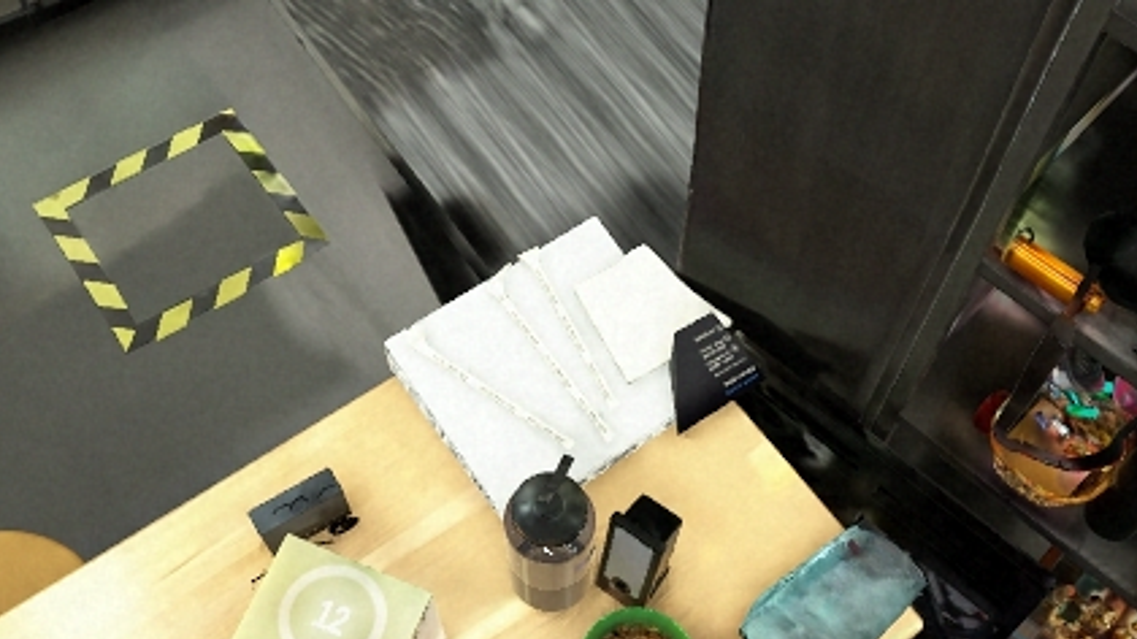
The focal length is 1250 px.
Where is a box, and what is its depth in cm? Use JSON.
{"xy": [372, 624], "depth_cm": 118.1}
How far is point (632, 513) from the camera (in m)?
1.238
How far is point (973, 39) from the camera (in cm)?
119.3
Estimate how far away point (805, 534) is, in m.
1.395
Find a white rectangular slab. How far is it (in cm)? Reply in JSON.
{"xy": [653, 307], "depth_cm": 145.4}
